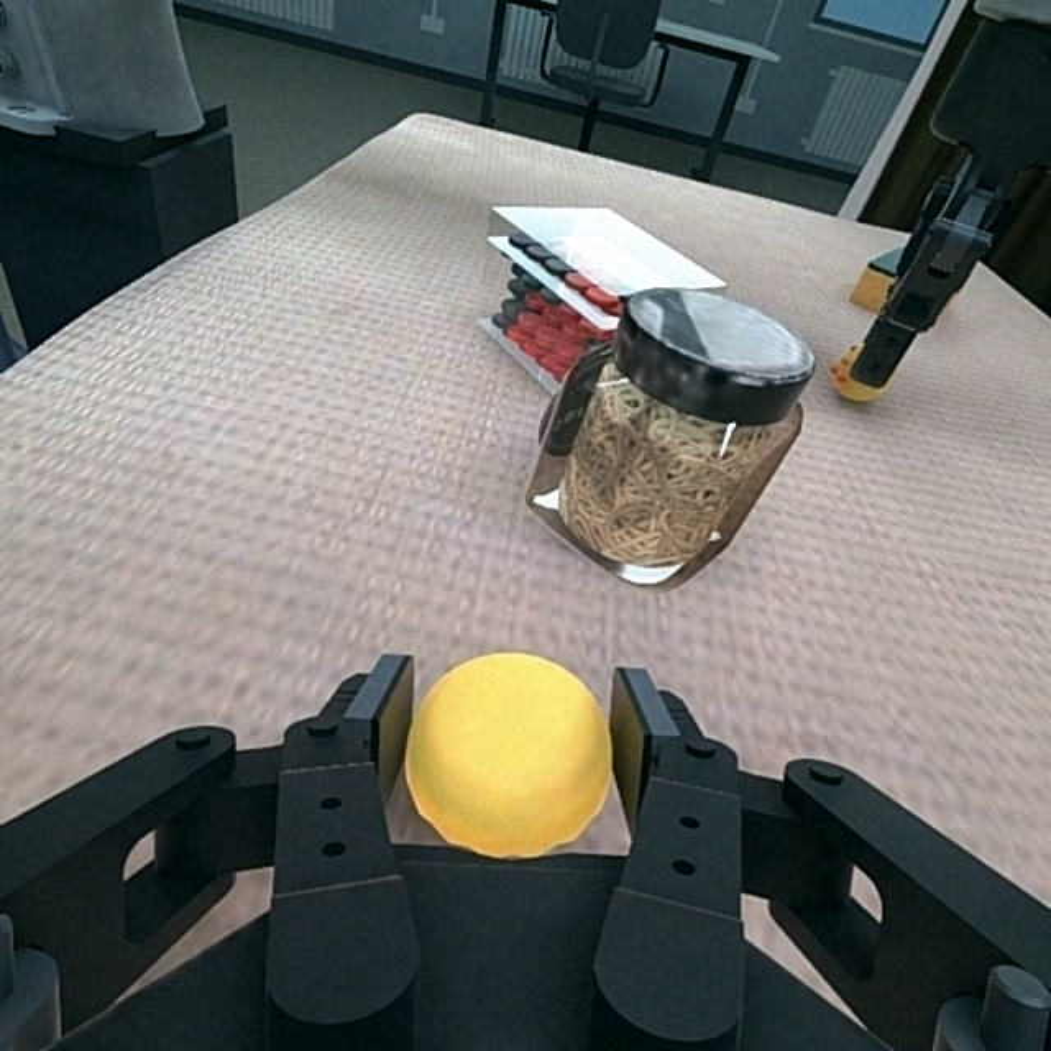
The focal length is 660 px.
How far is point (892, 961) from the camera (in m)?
0.08
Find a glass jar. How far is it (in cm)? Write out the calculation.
Pixel: (610, 501)
Endpoints: (552, 399), (746, 516)
Apparent size = √((746 - 552)² + (516 - 399)²) = 227 px
Actual size ≈ 8.5 cm
Distance = focal length · actual size / apparent size = 660 · 8.5 / 227 = 24.7 cm
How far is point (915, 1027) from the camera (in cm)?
7.9
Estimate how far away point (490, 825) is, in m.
0.13
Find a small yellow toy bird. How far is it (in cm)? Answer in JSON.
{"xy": [846, 385], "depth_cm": 41.3}
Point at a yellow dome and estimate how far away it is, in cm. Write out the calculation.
Pixel: (518, 780)
Endpoints: (406, 755), (612, 755)
Apparent size = 612 - 406 = 206 px
Actual size ≈ 4.5 cm
Distance = focal length · actual size / apparent size = 660 · 4.5 / 206 = 14.4 cm
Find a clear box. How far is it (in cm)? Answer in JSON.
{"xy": [549, 340], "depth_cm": 34.2}
